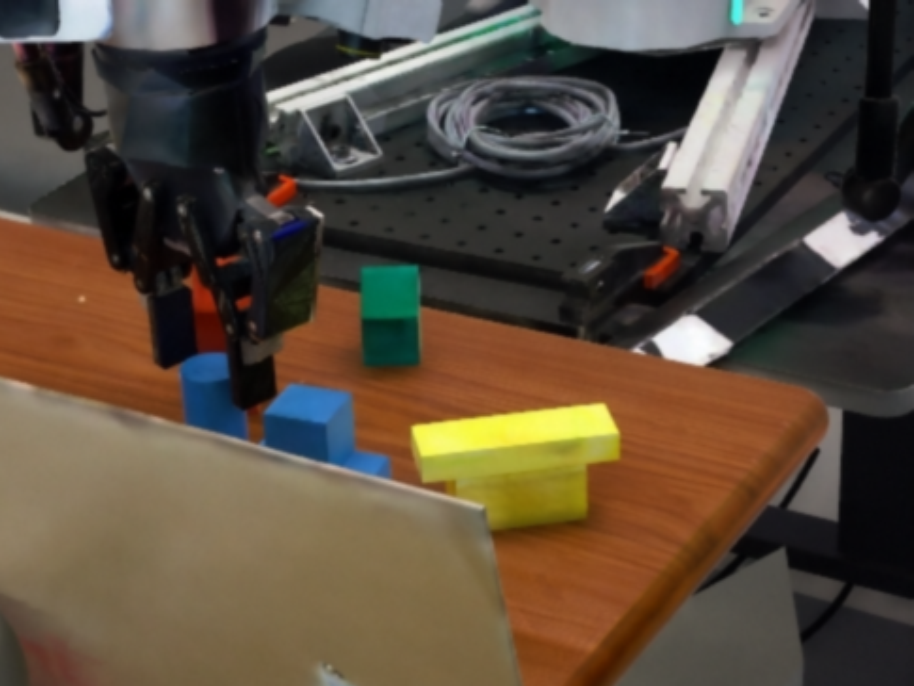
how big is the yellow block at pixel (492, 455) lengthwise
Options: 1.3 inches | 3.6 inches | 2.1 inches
3.6 inches
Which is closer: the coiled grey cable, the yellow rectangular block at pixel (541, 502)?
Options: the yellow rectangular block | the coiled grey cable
the yellow rectangular block
